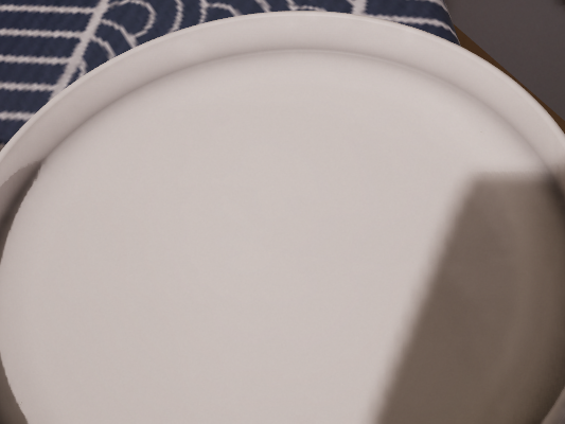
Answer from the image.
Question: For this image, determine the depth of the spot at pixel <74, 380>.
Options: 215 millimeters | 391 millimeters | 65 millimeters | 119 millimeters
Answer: 65 millimeters

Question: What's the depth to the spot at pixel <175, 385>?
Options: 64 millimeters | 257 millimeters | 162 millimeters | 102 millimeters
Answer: 64 millimeters

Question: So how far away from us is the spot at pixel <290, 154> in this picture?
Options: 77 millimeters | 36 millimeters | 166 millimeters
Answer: 77 millimeters

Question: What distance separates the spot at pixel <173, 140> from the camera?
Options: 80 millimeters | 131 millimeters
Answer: 80 millimeters

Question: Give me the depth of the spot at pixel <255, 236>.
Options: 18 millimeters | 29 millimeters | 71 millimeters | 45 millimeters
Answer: 71 millimeters

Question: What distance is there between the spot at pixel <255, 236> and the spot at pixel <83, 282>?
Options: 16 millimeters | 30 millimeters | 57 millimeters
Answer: 16 millimeters

